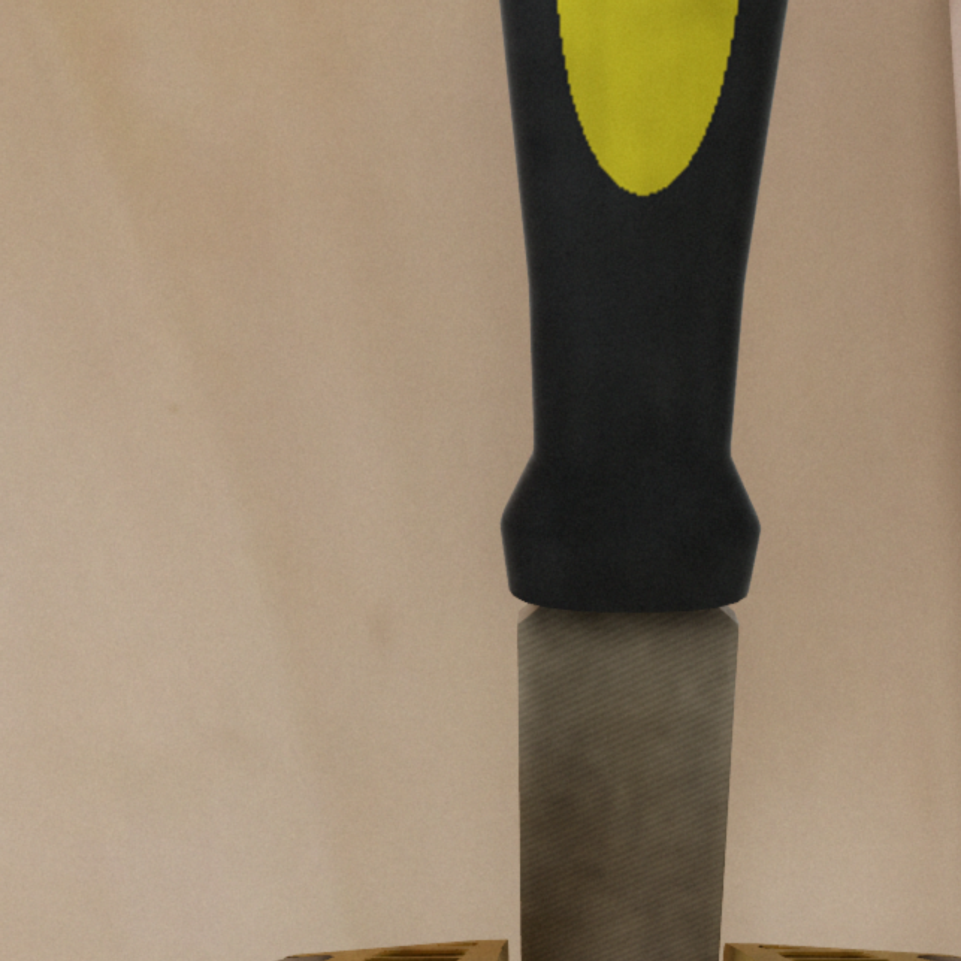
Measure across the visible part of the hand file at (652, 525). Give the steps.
Real size ≈ 2.9 cm
Edges: (501, 525), (760, 525)
Apparent size = 760 − 501 = 259 px
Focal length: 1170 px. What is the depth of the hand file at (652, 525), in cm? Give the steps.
Distance from the camera = focal length × real size / apparent size = 1170 × 2.9 / 259 = 13.1 cm
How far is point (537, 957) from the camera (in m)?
0.153
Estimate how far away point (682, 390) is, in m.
0.122
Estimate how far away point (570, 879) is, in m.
0.149
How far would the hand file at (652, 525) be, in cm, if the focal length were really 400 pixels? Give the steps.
Distance from the camera = focal length × real size / apparent size = 400 × 2.9 / 259 = 4.5 cm
